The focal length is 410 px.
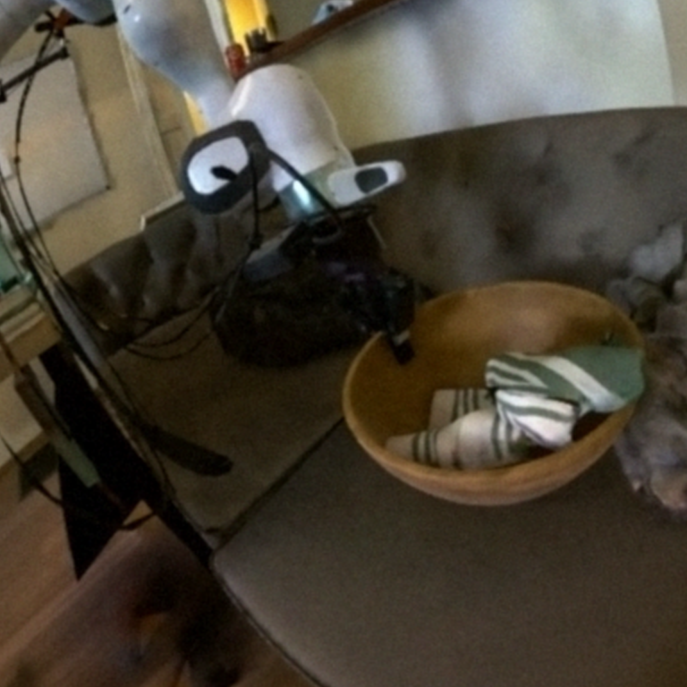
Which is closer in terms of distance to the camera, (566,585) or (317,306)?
(566,585)

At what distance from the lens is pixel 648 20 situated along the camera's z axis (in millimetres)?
382

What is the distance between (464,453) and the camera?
0.311m

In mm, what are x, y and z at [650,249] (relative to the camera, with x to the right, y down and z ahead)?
(414, -121, 439)

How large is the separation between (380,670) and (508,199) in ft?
2.159

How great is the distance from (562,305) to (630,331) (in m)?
0.113

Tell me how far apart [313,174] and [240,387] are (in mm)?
446

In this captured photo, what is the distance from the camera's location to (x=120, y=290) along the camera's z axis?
107.4 centimetres

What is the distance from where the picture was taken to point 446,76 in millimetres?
723

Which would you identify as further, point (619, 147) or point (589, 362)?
point (619, 147)

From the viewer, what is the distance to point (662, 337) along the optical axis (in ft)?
1.133

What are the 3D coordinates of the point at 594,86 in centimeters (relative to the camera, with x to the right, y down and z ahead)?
(42.9, -45.4, 52.7)

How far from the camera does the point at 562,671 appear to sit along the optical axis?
211mm

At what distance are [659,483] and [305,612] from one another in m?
0.345

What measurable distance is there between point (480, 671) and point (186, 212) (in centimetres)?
127.9

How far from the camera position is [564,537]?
306 millimetres

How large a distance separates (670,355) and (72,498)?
927 millimetres

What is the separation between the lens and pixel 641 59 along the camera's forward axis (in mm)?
436

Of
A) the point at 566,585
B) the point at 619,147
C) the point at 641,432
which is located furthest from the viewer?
the point at 619,147

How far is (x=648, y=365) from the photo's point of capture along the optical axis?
346mm

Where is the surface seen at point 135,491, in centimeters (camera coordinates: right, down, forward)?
(-39.5, 27.6, 67.7)

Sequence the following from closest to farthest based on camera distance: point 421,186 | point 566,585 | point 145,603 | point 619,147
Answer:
point 566,585 < point 619,147 < point 421,186 < point 145,603
